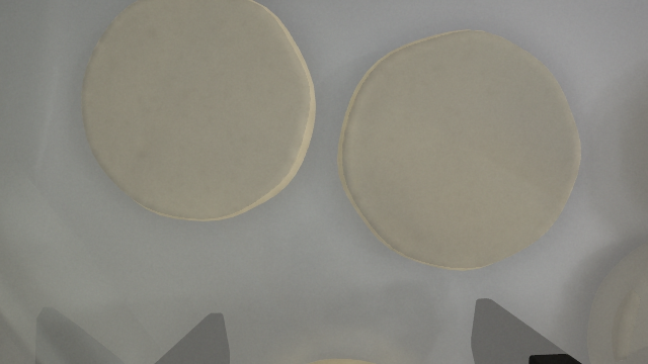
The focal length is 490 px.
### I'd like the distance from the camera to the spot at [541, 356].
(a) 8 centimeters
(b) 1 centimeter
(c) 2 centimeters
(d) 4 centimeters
a

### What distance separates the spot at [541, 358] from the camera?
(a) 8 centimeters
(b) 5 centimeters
a

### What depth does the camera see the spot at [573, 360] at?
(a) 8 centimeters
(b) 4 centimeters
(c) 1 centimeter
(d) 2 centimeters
a

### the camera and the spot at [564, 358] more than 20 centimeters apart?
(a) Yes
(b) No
b

